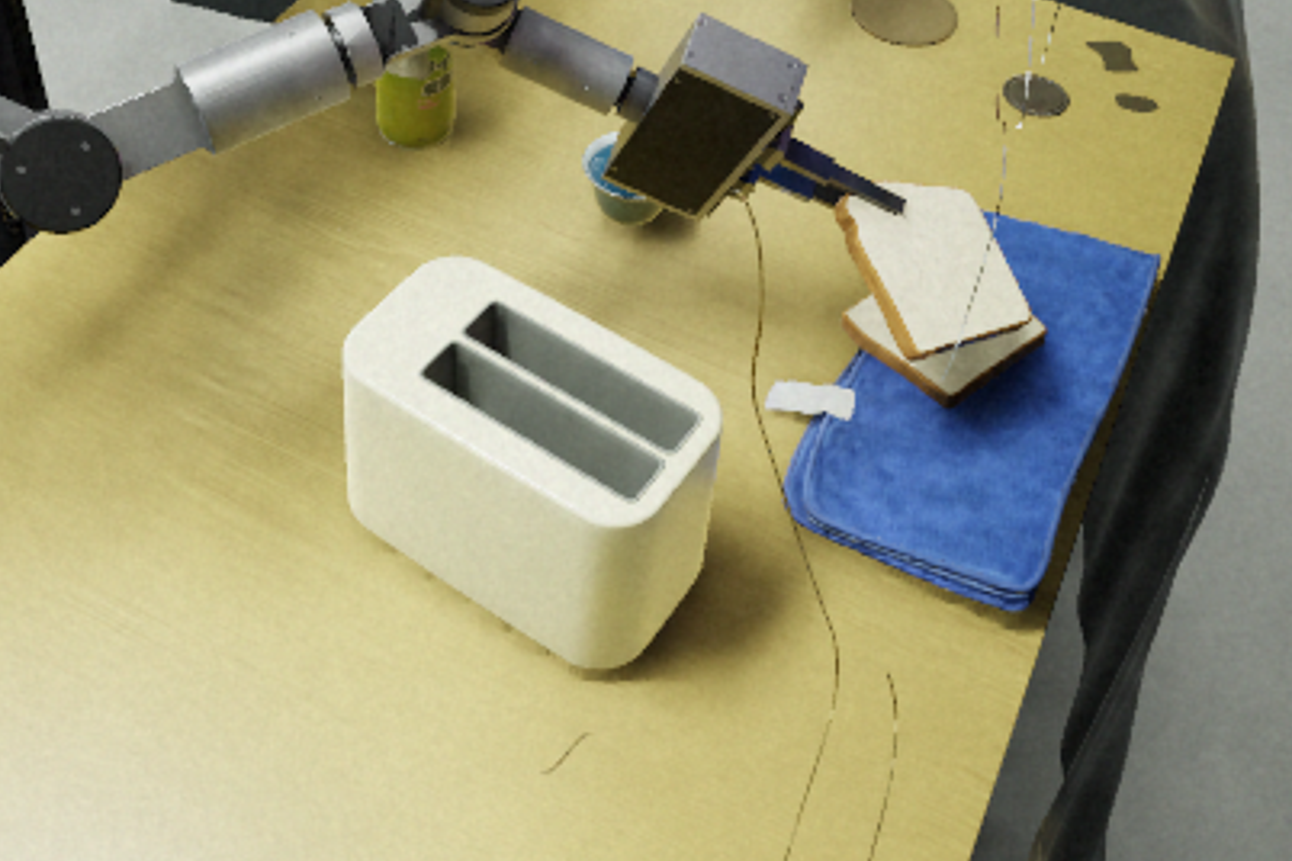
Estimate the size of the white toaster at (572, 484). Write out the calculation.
True span ≈ 25.8 cm
Edges: (344, 348), (701, 562)
Span in pixels = sqrt((701 - 344)^2 + (562 - 348)^2) = 416 px
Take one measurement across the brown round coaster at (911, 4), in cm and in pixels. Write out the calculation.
True span ≈ 10.1 cm
Edges: (852, 14), (956, 14)
Span in pixels = 956 - 852 = 104 px
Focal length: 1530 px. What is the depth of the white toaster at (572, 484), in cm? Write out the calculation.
Distance from the camera = focal length * true span / span in pixels = 1530 * 25.8 / 416 = 94.9 cm
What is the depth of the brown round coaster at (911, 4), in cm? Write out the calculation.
Distance from the camera = focal length * true span / span in pixels = 1530 * 10.1 / 104 = 148.6 cm
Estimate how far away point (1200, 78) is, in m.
1.412
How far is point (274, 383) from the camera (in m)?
1.116
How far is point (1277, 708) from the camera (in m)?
1.782
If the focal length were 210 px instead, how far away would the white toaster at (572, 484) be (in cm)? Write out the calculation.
Distance from the camera = focal length * true span / span in pixels = 210 * 25.8 / 416 = 13.0 cm
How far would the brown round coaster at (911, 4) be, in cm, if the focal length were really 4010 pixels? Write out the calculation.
Distance from the camera = focal length * true span / span in pixels = 4010 * 10.1 / 104 = 389.4 cm
